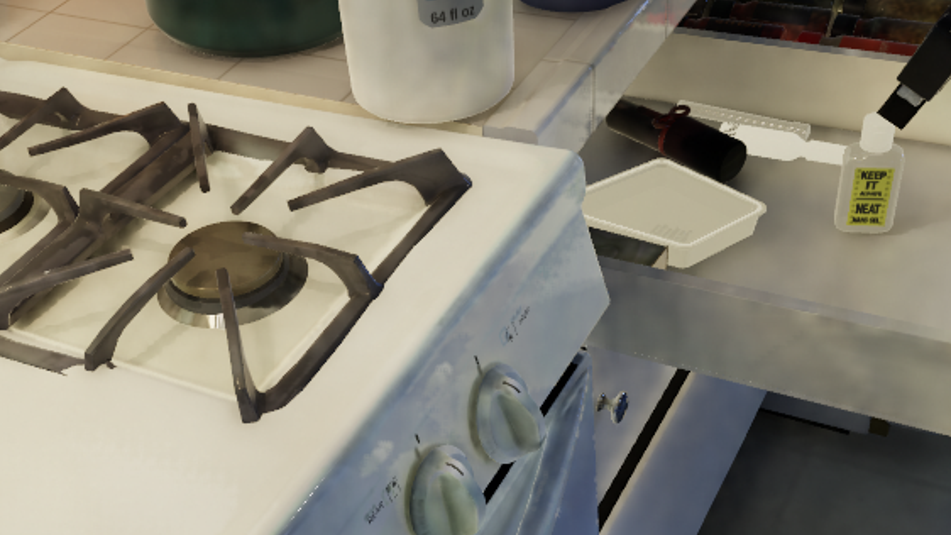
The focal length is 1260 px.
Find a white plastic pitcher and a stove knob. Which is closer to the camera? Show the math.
White plastic pitcher: at (420, 9), depth ~ 81.2 cm
Stove knob: at (459, 500), depth ~ 69.0 cm
Compare the depths: 69.0 < 81.2
Closer to the camera: stove knob
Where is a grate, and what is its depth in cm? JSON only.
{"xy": [76, 117], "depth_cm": 98.2}
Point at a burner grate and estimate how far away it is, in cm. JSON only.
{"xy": [141, 193], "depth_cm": 87.4}
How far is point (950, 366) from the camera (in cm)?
80.3
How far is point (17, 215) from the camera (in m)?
0.90
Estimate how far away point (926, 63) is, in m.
0.83
